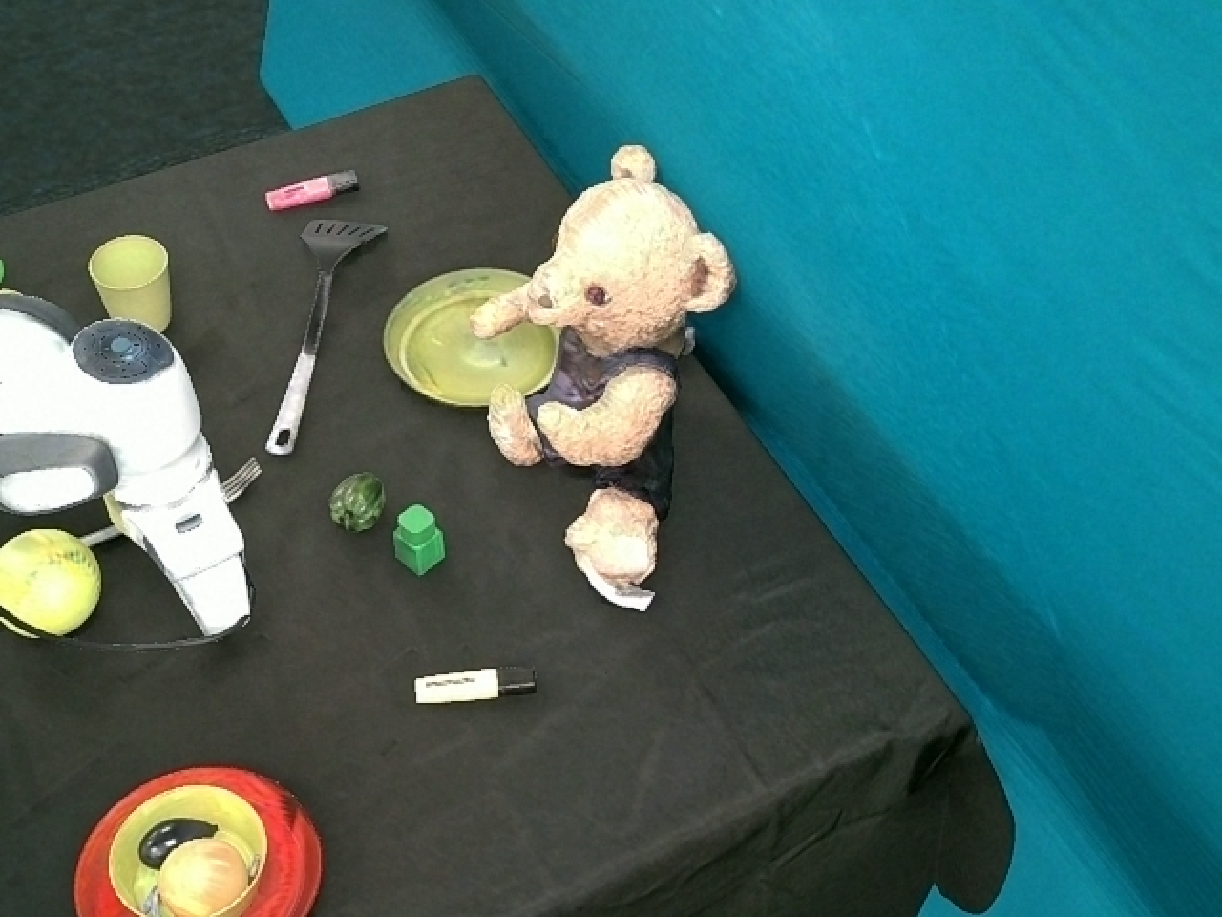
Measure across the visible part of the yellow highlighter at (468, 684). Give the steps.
True size ≈ 7.1 cm
Endpoints: (416, 689), (500, 682)
Size in the image = √((500 − 416)² + (689 − 682)²) = 84 px
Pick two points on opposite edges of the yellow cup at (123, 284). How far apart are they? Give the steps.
True size ≈ 6.8 cm
Endpoints: (97, 286), (169, 282)
Size in the image = √((169 − 97)² + (286 − 282)²) = 72 px
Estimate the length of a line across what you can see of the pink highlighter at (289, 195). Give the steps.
True size ≈ 6.9 cm
Endpoints: (267, 201), (331, 185)
Size in the image = √((331 − 267)² + (201 − 185)²) = 66 px
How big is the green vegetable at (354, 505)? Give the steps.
True size ≈ 5.1 cm
Endpoints: (343, 523), (374, 477)
Size in the image = √((374 − 343)² + (523 − 477)²) = 55 px
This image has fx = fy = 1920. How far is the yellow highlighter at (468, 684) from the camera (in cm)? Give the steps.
Distance from the camera = focal length × true size ÷ size in the image = 1920 × 7.1 ÷ 84 = 162.3 cm
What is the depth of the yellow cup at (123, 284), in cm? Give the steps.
Distance from the camera = focal length × true size ÷ size in the image = 1920 × 6.8 ÷ 72 = 181.3 cm
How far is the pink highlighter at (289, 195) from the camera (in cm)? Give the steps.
Distance from the camera = focal length × true size ÷ size in the image = 1920 × 6.9 ÷ 66 = 200.7 cm
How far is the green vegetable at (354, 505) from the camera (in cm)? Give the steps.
Distance from the camera = focal length × true size ÷ size in the image = 1920 × 5.1 ÷ 55 = 178.0 cm
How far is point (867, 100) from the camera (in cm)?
132.3
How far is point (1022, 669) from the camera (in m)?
1.495
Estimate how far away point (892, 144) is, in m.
1.314
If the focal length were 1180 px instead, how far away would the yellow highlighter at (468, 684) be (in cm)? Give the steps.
Distance from the camera = focal length × true size ÷ size in the image = 1180 × 7.1 ÷ 84 = 99.7 cm
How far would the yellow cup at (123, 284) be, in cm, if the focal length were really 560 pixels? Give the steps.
Distance from the camera = focal length × true size ÷ size in the image = 560 × 6.8 ÷ 72 = 52.9 cm
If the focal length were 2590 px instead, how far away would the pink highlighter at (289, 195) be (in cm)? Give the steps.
Distance from the camera = focal length × true size ÷ size in the image = 2590 × 6.9 ÷ 66 = 270.8 cm
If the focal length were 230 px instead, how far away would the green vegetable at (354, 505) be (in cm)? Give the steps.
Distance from the camera = focal length × true size ÷ size in the image = 230 × 5.1 ÷ 55 = 21.3 cm
